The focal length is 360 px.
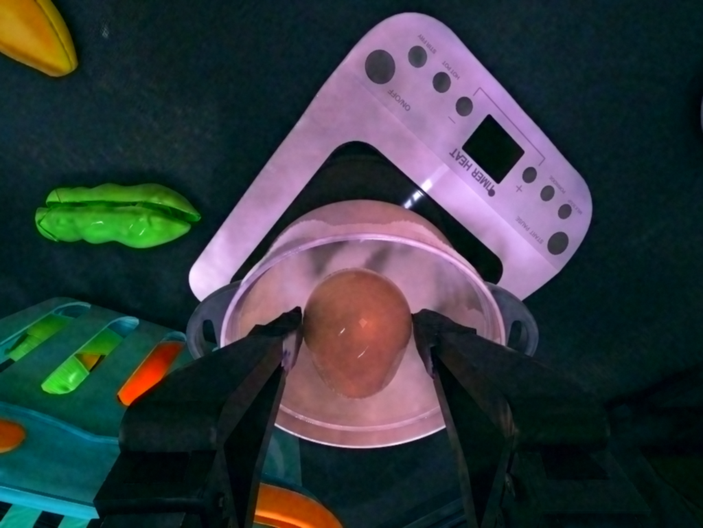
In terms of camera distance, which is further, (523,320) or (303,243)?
(523,320)

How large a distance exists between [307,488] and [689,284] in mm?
359

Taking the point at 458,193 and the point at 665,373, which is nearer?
the point at 458,193

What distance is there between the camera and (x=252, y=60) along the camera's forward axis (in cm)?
17.7

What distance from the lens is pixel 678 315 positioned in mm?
251

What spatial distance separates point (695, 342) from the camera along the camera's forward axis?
262 millimetres

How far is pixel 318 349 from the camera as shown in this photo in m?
0.135

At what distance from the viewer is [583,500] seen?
6.7 cm

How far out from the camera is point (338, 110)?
156mm

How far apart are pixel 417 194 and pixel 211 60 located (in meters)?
0.119

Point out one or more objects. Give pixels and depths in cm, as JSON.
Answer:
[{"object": "brown egg", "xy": [348, 313], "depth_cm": 12.8}, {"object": "green toy vegetable", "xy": [185, 207], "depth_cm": 19.9}, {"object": "green toy pea pod", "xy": [99, 219], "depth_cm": 18.7}]

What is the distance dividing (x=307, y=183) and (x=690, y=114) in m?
0.200

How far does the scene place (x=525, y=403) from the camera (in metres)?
0.079

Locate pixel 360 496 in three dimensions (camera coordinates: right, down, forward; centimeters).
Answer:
(0.9, 23.3, 36.5)

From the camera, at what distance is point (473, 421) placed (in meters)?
0.116

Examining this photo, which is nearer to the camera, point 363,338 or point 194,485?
point 194,485

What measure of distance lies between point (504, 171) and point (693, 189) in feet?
0.415

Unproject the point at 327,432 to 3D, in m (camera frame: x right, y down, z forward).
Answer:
(-0.012, 0.084, 0.181)
